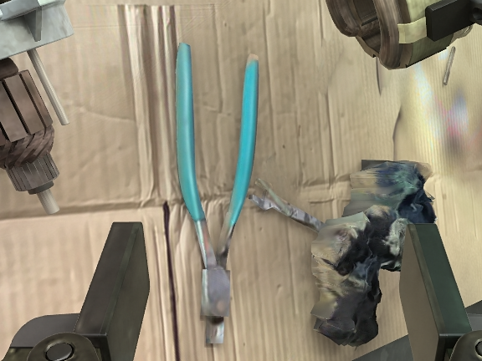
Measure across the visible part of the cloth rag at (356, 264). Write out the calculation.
True size: about 19.5 cm
Endpoints: (321, 333), (410, 161)
Size in the image = sqrt((410 - 321)^2 + (333 - 161)^2) = 194 px
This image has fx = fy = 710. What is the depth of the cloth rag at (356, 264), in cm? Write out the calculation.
Distance from the camera = focal length * true size / size in the image = 710 * 19.5 / 194 = 71.4 cm
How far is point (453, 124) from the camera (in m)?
0.95
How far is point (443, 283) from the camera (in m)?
0.14
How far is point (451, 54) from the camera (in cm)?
95.1
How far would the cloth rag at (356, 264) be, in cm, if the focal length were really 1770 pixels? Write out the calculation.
Distance from the camera = focal length * true size / size in the image = 1770 * 19.5 / 194 = 177.9 cm
